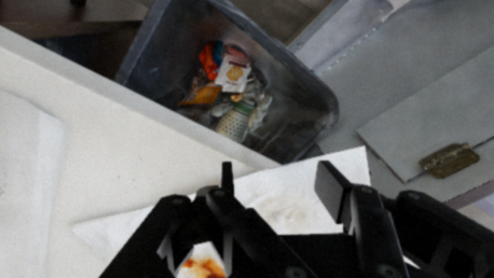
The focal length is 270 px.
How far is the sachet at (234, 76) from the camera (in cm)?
62.7
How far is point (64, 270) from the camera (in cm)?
30.9
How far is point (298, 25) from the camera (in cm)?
93.7
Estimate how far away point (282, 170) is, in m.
0.227
